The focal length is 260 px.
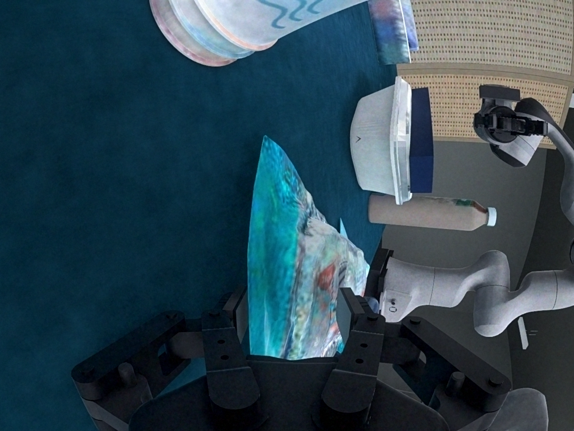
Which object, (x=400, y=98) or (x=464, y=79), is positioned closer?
(x=400, y=98)

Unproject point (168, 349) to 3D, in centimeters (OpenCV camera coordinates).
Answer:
(-5.1, 5.8, 9.6)

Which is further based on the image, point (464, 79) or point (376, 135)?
point (464, 79)

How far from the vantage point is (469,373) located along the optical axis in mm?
58

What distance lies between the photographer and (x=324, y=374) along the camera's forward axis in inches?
2.74

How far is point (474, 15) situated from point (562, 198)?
907 mm

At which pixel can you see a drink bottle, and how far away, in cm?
(378, 207), 42.8 cm

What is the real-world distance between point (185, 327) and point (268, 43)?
0.136 metres

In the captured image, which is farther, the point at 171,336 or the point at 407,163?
the point at 407,163

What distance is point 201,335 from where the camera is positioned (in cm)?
9.9

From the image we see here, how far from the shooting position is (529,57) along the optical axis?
2.257 ft

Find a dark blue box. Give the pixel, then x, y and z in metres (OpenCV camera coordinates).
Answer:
(423, 125), at (0.168, -0.111, 0.282)

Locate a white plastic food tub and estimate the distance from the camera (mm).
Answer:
(374,110), 312 mm

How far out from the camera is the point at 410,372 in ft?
0.290

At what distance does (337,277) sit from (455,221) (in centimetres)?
31.4

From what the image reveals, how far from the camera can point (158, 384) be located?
3.10 inches

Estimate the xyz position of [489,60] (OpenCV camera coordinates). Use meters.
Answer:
(0.949, -0.725, 0.823)

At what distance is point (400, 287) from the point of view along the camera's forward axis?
649mm

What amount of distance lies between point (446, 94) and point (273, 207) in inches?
54.75

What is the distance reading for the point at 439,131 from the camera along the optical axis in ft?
4.195
